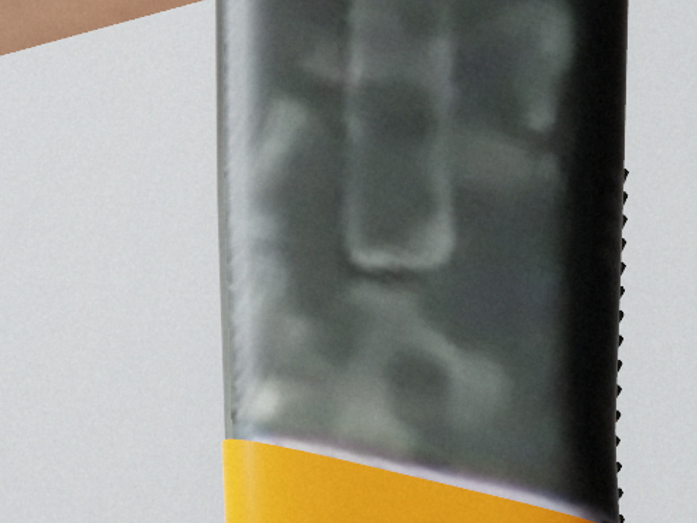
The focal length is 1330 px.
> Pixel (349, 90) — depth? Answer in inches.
4.6 in
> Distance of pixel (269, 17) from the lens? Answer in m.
0.120 m
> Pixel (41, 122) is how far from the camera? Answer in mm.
226 mm
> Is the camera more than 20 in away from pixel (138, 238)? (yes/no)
no
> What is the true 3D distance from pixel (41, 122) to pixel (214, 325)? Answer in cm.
4.7 cm
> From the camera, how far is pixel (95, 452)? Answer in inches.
8.1 in
